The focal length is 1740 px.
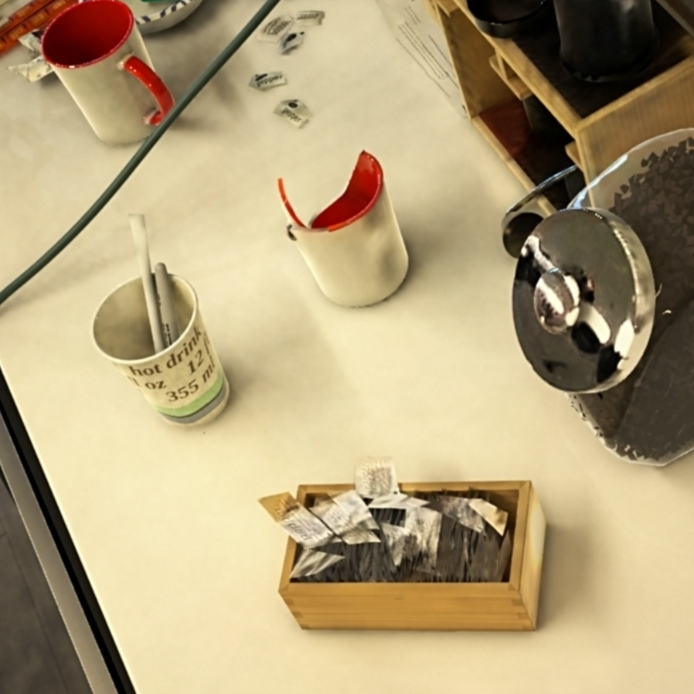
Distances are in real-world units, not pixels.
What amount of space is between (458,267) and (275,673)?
383 mm

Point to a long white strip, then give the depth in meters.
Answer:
(137, 231), 1.364 meters

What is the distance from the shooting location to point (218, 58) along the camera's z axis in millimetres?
1488

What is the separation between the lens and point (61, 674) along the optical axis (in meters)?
2.362

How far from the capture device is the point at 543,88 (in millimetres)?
1273

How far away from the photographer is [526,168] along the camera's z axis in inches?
58.22

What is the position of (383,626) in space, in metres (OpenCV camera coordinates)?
(0.027, 0.203, 1.261)

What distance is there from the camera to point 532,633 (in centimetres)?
123.3

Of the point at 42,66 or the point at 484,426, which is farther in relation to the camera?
the point at 42,66

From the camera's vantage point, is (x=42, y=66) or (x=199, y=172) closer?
(x=199, y=172)

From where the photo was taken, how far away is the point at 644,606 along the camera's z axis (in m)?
1.221

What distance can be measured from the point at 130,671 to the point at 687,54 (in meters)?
0.614

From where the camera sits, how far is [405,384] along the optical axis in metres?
1.394

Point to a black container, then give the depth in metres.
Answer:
(607, 35), 1.218 metres

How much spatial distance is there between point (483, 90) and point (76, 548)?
0.527 metres

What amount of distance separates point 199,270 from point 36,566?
42.12 inches

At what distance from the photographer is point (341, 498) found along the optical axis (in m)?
1.264

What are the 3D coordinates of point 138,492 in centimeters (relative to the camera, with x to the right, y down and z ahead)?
(-16.9, 11.8, 140.6)

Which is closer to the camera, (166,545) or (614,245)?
(614,245)
